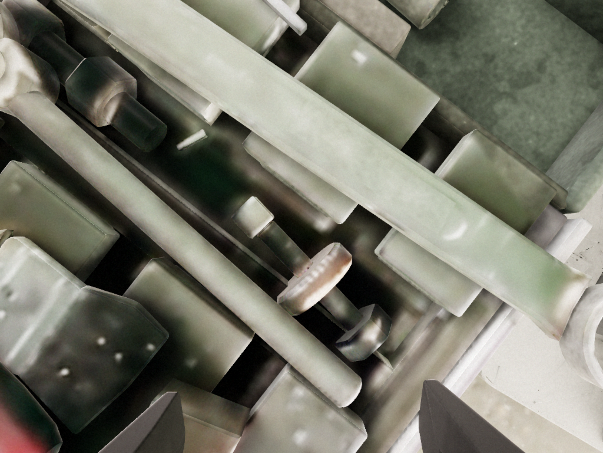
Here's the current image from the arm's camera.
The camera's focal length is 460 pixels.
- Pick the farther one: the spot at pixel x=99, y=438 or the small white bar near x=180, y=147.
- The small white bar near x=180, y=147.
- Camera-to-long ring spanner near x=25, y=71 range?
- About 159mm.
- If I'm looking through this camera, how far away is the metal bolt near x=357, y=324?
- About 174mm.
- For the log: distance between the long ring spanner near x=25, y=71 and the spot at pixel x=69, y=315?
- About 85mm.
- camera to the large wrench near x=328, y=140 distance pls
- About 152mm.
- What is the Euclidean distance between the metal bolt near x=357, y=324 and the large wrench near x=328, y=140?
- About 70mm.
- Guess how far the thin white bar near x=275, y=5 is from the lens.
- About 160mm.
